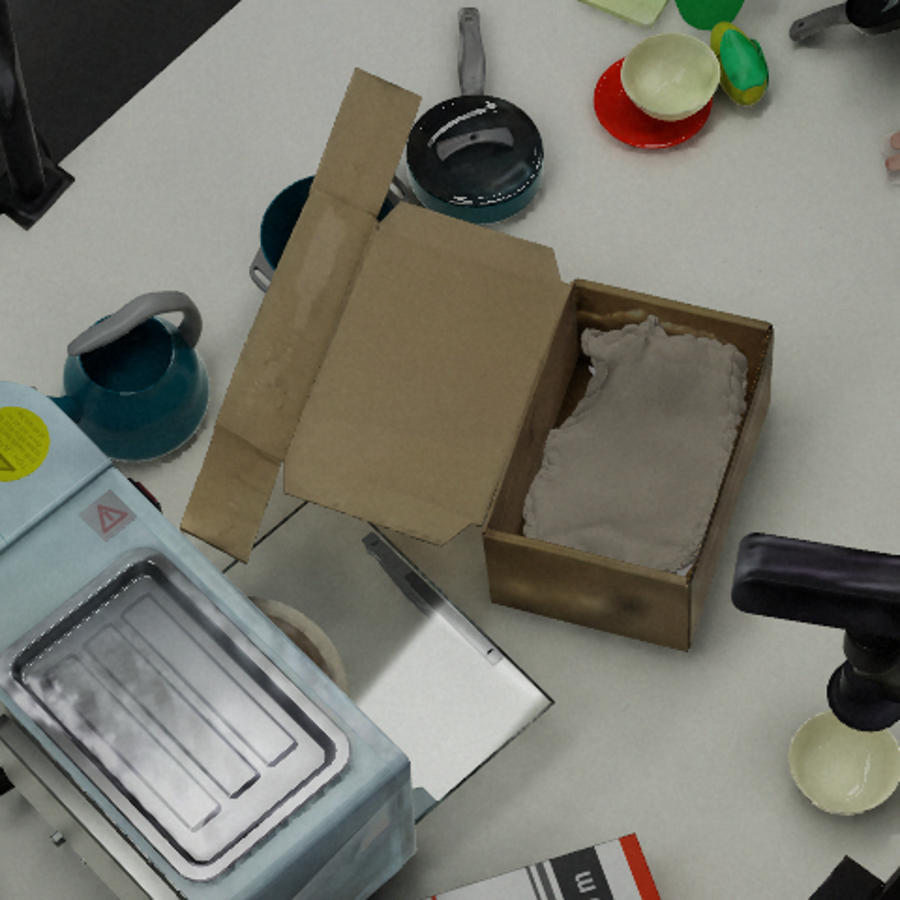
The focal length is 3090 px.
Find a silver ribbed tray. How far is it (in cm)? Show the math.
Pixel: (156, 645)
Edge pixels: (95, 785), (249, 638)
Span in pixels = √((249 - 95)² + (785 - 638)²) = 213 px
Actual span ≈ 14.9 cm
Depth = focal length · actual span / span in pixels = 3090 · 14.9 / 213 = 216.2 cm
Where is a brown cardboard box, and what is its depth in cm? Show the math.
Pixel: (469, 389)
Edge pixels: (262, 302), (747, 470)
Span in pixels = √((747 - 262)² + (470 - 302)²) = 513 px
Actual span ≈ 38.7 cm
Depth = focal length · actual span / span in pixels = 3090 · 38.7 / 513 = 233.1 cm
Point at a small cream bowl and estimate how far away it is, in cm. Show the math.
Pixel: (679, 68)
Edge pixels: (638, 106), (702, 42)
Span in pixels = √((702 - 638)² + (106 - 42)²) = 91 px
Actual span ≈ 7.5 cm
Depth = focal length · actual span / span in pixels = 3090 · 7.5 / 91 = 254.7 cm
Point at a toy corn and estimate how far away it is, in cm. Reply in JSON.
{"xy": [754, 81], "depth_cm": 256.0}
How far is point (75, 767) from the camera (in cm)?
211.6
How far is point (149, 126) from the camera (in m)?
2.621
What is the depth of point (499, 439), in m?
2.327
